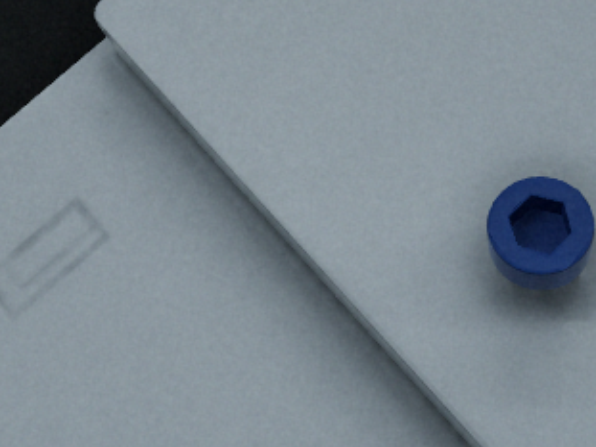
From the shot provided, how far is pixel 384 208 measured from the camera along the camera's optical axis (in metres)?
0.18

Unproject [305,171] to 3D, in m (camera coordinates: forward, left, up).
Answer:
(0.182, -0.001, 0.007)

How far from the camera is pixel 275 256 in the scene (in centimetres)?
19.3

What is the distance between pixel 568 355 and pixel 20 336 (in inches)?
3.26

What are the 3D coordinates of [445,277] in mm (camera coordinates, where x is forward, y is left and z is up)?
(174, -20, -7)

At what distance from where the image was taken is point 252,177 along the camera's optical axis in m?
0.18

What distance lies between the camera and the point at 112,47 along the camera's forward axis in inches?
8.22

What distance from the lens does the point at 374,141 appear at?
18.1 centimetres

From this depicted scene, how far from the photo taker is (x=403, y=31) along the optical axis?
0.609 feet

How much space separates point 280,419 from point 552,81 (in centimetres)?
6.2

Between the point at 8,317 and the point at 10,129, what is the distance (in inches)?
1.27

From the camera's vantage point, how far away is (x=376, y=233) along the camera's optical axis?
0.18 meters

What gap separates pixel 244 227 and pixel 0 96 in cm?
5.5

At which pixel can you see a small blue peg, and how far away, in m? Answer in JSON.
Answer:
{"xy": [556, 225], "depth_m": 0.163}

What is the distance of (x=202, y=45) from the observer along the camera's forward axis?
0.625ft
